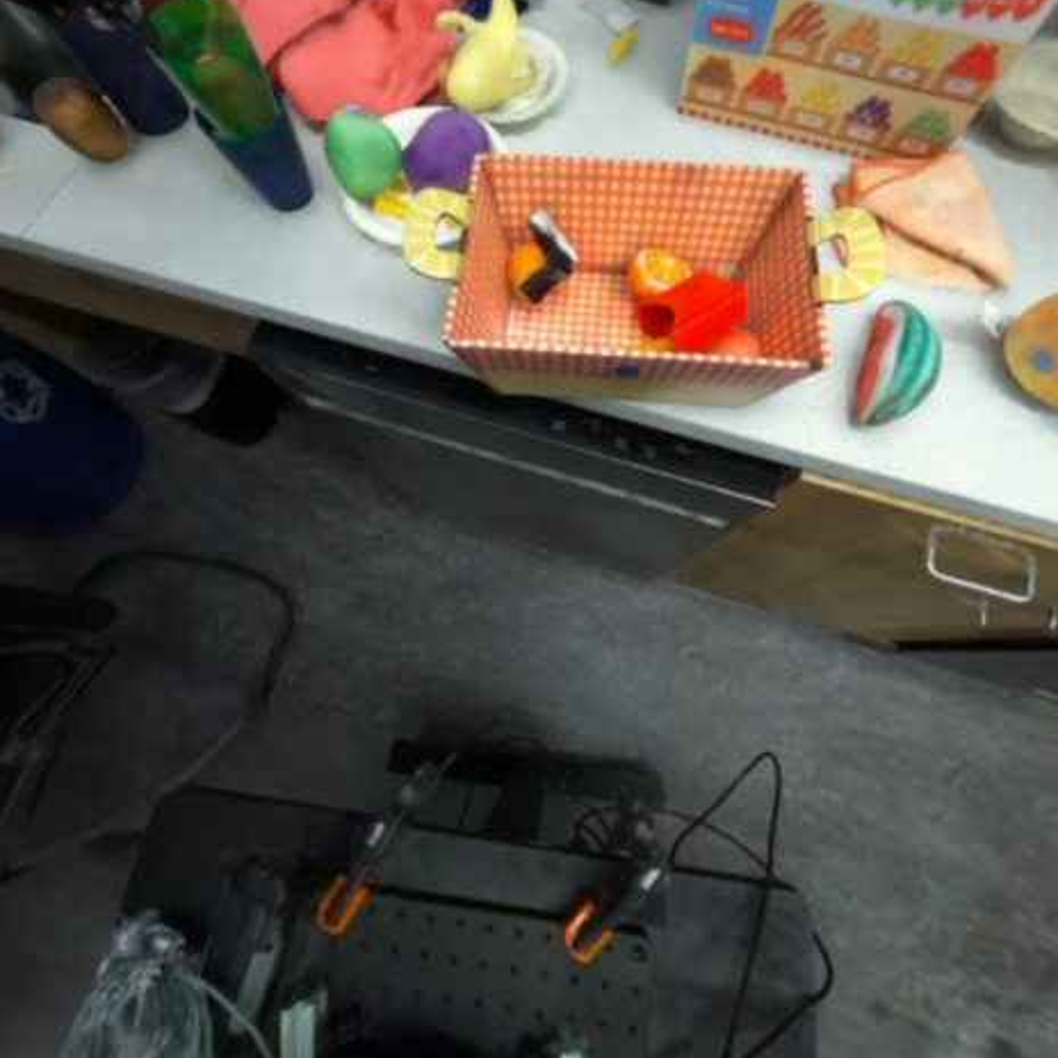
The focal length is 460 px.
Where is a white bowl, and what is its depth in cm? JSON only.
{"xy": [1056, 115], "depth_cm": 50.8}
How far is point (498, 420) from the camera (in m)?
0.477
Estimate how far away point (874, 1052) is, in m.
0.964
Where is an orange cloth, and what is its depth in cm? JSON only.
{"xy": [956, 240], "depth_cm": 43.3}
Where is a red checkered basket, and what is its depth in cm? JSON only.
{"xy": [621, 199], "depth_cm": 38.1}
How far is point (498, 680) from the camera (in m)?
1.174
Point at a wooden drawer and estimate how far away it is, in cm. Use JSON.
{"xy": [899, 536], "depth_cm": 48.5}
